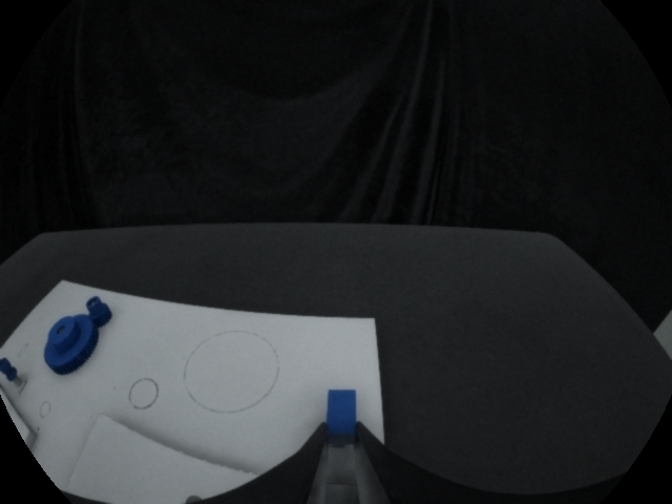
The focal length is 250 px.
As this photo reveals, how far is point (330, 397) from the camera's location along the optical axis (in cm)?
9.4

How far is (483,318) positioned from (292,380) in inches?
5.95

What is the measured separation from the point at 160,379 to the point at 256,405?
0.067 m

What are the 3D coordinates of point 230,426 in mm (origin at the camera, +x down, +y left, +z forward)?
(89, 54, 99)

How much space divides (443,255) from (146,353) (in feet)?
0.942

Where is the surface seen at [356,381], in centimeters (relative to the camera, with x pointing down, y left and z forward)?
(7.2, -1.1, 12.8)

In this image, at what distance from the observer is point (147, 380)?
0.112m

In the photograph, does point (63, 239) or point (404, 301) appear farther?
point (63, 239)

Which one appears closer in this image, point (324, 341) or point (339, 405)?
point (339, 405)

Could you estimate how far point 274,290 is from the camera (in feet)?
0.680

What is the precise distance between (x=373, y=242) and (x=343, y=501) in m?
0.248

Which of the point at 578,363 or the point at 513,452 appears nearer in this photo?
the point at 513,452

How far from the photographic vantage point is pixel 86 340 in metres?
0.115

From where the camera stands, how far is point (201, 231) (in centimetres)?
30.9

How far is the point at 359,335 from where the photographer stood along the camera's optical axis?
6.22 inches

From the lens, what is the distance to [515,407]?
0.104m

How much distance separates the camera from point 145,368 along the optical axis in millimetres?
120
